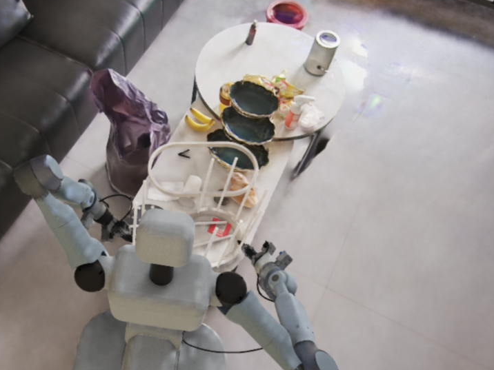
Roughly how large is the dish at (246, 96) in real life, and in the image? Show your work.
Physical size ≈ 20.3 cm
Opposite edges: (228, 89), (278, 109)
Size in the image = √((278 − 228)² + (109 − 89)²) = 54 px
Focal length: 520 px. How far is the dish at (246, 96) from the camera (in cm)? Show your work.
Distance from the camera = focal length × physical size / size in the image = 520 × 20.3 / 54 = 195.5 cm
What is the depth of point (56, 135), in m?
2.42
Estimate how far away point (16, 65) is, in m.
2.49
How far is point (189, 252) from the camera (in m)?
1.33
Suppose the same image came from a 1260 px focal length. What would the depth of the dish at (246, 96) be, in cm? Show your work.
Distance from the camera = focal length × physical size / size in the image = 1260 × 20.3 / 54 = 473.7 cm
